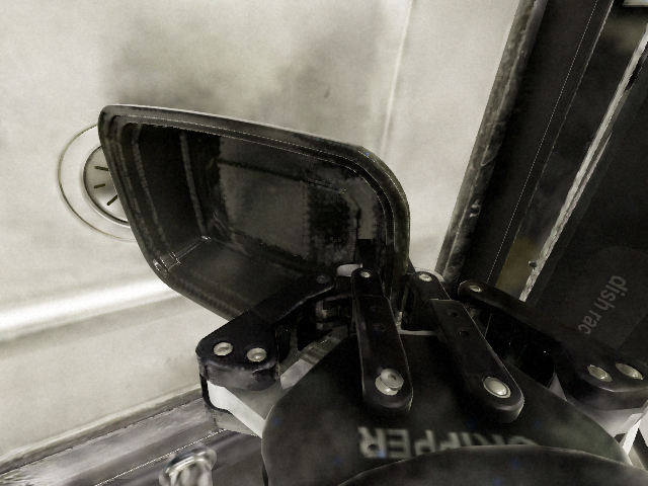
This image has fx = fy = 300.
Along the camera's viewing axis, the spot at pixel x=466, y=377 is 75 mm out.
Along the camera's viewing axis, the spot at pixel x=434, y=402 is 75 mm out.
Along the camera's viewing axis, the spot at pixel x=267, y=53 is 272 mm out.
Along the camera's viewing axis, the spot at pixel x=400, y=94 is 331 mm out.
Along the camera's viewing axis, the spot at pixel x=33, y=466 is 199 mm out.
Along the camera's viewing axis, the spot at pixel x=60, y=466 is 209 mm out.
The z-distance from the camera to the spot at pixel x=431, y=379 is 82 mm.
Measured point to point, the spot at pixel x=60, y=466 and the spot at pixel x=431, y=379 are 273 mm apart.
